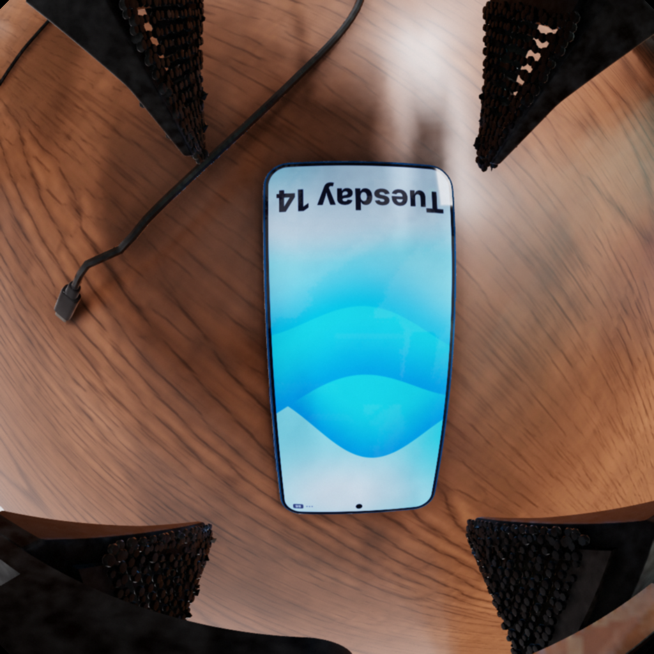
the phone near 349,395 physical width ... 75mm.
